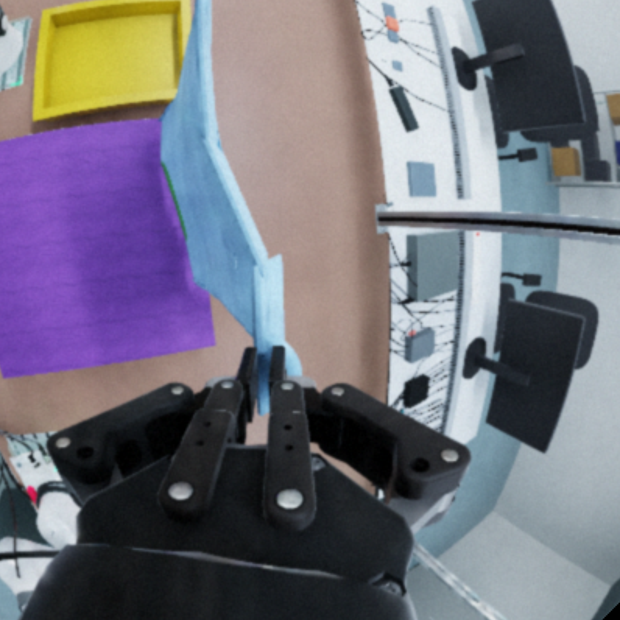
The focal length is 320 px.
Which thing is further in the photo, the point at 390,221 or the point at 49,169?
the point at 390,221

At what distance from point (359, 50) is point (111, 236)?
85.4 cm

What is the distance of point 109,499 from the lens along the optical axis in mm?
62

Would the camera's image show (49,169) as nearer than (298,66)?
Yes

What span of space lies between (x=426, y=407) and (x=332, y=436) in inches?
50.42

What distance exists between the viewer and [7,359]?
0.429 m

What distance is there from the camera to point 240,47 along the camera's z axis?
590 mm

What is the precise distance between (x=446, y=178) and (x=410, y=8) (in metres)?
0.685

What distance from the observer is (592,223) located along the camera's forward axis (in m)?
0.383

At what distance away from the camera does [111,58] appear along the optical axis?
457 millimetres

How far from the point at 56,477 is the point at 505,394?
1.582 m

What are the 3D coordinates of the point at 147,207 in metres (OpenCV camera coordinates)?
(-0.292, -0.181, 0.511)

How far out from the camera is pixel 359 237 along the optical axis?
0.875 metres

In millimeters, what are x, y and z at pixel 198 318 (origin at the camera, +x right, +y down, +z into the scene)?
(-217, 19, 610)

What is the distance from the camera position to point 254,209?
717mm

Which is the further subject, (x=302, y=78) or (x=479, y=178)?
(x=479, y=178)

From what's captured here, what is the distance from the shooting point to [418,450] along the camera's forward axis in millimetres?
83
